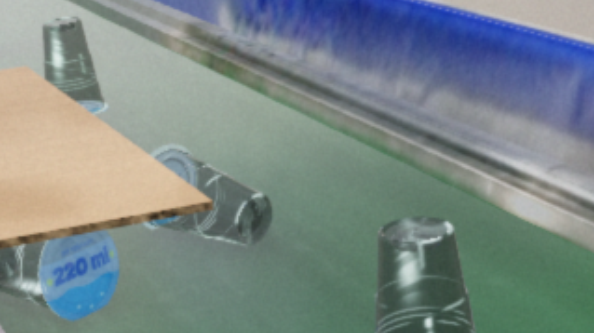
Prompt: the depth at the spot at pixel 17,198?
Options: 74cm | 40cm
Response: 40cm

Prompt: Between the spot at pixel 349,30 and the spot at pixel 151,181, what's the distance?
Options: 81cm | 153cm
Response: 81cm

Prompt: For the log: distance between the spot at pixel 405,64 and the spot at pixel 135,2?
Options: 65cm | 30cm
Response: 65cm

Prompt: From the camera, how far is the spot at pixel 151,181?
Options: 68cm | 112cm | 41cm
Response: 41cm

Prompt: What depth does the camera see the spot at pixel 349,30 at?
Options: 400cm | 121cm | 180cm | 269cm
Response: 121cm

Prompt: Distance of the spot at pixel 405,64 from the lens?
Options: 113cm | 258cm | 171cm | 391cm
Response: 113cm

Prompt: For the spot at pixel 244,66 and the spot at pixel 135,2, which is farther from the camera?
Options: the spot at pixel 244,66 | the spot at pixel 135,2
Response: the spot at pixel 135,2

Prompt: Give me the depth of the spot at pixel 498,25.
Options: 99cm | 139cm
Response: 99cm

